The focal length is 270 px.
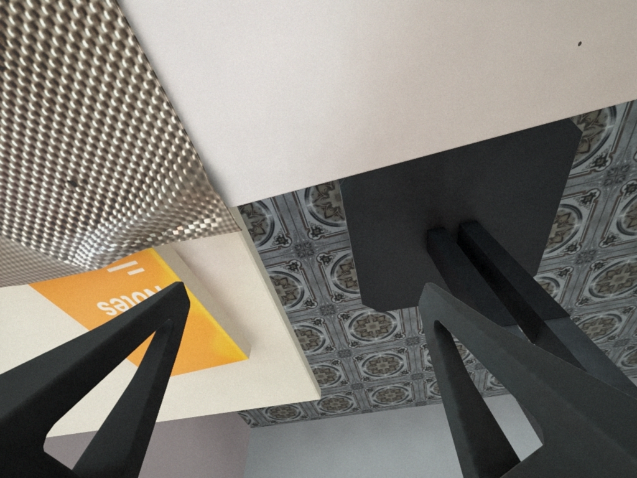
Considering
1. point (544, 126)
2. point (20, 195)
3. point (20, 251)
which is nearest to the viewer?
point (20, 195)

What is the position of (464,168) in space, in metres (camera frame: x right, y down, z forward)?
(0.382, -0.184, 0.704)

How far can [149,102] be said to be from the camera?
0.501 feet

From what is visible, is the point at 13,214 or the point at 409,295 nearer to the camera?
the point at 13,214

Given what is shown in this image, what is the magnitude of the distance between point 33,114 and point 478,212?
88.6 centimetres

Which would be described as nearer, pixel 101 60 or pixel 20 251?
pixel 101 60

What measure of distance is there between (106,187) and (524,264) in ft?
3.63

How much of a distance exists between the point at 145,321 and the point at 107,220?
143 mm

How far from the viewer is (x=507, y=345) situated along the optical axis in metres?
0.07

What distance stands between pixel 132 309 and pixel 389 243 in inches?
31.49

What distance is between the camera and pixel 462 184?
0.73 metres

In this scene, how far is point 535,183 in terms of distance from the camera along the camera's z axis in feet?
2.40

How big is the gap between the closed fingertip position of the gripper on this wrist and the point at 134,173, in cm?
14.5

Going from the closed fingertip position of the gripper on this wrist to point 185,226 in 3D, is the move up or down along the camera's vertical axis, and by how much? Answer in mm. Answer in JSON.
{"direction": "up", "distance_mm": 32}

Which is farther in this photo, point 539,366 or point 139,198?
point 139,198

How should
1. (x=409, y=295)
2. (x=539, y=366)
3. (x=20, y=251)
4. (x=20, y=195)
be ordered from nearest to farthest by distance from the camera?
(x=539, y=366)
(x=20, y=195)
(x=20, y=251)
(x=409, y=295)

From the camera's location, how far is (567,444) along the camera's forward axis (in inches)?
2.09

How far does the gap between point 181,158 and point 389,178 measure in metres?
0.62

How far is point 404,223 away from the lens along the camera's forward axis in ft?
2.61

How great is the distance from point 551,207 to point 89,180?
1.02m

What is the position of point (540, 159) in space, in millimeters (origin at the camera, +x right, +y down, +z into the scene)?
(571, -204, 696)

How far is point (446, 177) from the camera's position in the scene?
2.353 feet

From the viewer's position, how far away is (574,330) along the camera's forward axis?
19.23 inches

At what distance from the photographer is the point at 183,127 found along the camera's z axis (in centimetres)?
16.2

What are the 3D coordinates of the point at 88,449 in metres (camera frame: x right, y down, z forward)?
(-0.069, 0.063, 0.081)

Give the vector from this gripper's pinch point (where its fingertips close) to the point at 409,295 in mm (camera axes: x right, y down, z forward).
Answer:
(333, 182, 858)

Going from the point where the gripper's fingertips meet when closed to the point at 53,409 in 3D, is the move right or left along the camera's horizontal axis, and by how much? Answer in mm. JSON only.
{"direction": "left", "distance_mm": 50}
